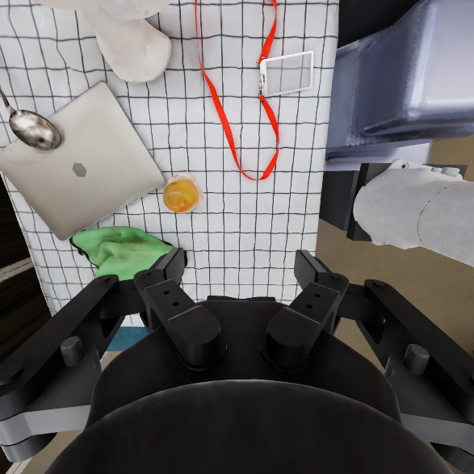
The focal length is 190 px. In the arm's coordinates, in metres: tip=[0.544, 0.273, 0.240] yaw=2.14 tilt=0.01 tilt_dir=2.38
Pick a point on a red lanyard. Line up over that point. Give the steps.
Red lanyard: pixel (226, 128)
Spot straight below the gripper: (236, 202)
Offset right in the picture ≈ -0.024 m
Offset up in the picture ≈ 0.151 m
Picture right, in the arm's axes = (cos(yaw), sin(yaw)) = (cos(2.14), sin(2.14)) = (-0.539, 0.842)
Picture up, in the arm's axes = (-sin(yaw), cos(yaw)) = (-0.842, -0.539)
Move = offset right * picture right + offset up * picture up = -0.024 * (-0.539, 0.842) + 0.151 * (-0.842, -0.539) = (-0.114, -0.102) m
Target = tip + move = (0.544, 0.273) + (-0.114, -0.102) = (0.430, 0.171) m
Distance to move = sqrt((-0.114)^2 + (-0.102)^2) = 0.153 m
Lined up before moving (within 0.02 m)? 0.153 >= 0.02, so no
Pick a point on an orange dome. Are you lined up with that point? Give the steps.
Orange dome: pixel (179, 196)
Spot straight below the gripper: (236, 202)
Offset right in the picture ≈ -0.115 m
Offset up in the picture ≈ 0.018 m
Picture right, in the arm's axes = (cos(yaw), sin(yaw)) = (cos(2.14), sin(2.14)) = (-0.539, 0.842)
Picture up, in the arm's axes = (-sin(yaw), cos(yaw)) = (-0.842, -0.539)
Move = offset right * picture right + offset up * picture up = -0.115 * (-0.539, 0.842) + 0.018 * (-0.842, -0.539) = (0.047, -0.107) m
Target = tip + move = (0.544, 0.273) + (0.047, -0.107) = (0.591, 0.166) m
Distance to move = sqrt(0.047^2 + (-0.107)^2) = 0.117 m
Lined up (within 0.02 m)? 0.117 >= 0.02, so no
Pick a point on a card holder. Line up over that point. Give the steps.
Card holder: pixel (284, 81)
Spot straight below the gripper: (236, 202)
Offset right in the picture ≈ 0.087 m
Offset up in the picture ≈ 0.233 m
Picture right, in the arm's axes = (cos(yaw), sin(yaw)) = (cos(2.14), sin(2.14)) = (-0.539, 0.842)
Picture up, in the arm's axes = (-sin(yaw), cos(yaw)) = (-0.842, -0.539)
Move = offset right * picture right + offset up * picture up = 0.087 * (-0.539, 0.842) + 0.233 * (-0.842, -0.539) = (-0.243, -0.052) m
Target = tip + move = (0.544, 0.273) + (-0.243, -0.052) = (0.301, 0.221) m
Distance to move = sqrt((-0.243)^2 + (-0.052)^2) = 0.249 m
Lined up before moving (within 0.02 m)? 0.249 >= 0.02, so no
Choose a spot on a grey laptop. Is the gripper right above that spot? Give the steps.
Grey laptop: pixel (85, 188)
Spot straight below the gripper: (236, 202)
Offset right in the picture ≈ -0.331 m
Offset up in the picture ≈ 0.027 m
Picture right, in the arm's axes = (cos(yaw), sin(yaw)) = (cos(2.14), sin(2.14)) = (-0.539, 0.842)
Picture up, in the arm's axes = (-sin(yaw), cos(yaw)) = (-0.842, -0.539)
Move = offset right * picture right + offset up * picture up = -0.331 * (-0.539, 0.842) + 0.027 * (-0.842, -0.539) = (0.156, -0.293) m
Target = tip + move = (0.544, 0.273) + (0.156, -0.293) = (0.700, -0.020) m
Distance to move = sqrt(0.156^2 + (-0.293)^2) = 0.332 m
Lined up (within 0.02 m)? 0.332 >= 0.02, so no
